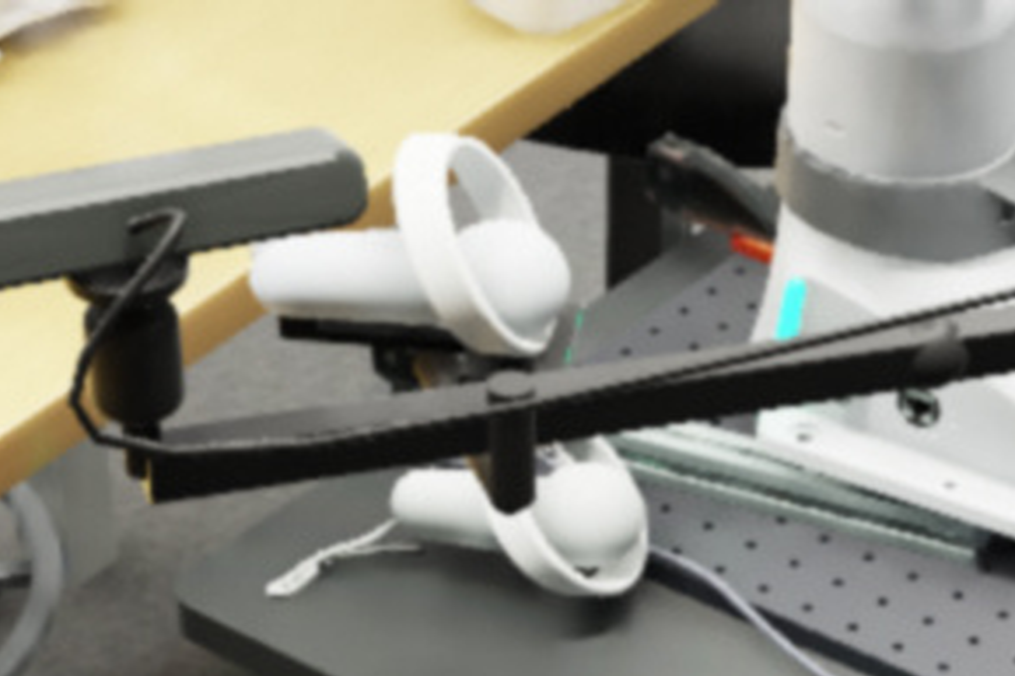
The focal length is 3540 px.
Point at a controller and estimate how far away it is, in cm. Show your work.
Pixel: (428, 271)
Opposite edges: (399, 322), (434, 133)
Apparent size = sqrt((434 - 399)**2 + (322 - 133)**2) = 192 px
Real size ~ 7.5 cm
Depth = focal length * real size / apparent size = 3540 * 7.5 / 192 = 138.3 cm
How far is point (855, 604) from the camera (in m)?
1.660
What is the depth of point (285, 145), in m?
1.245
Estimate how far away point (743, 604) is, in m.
1.653
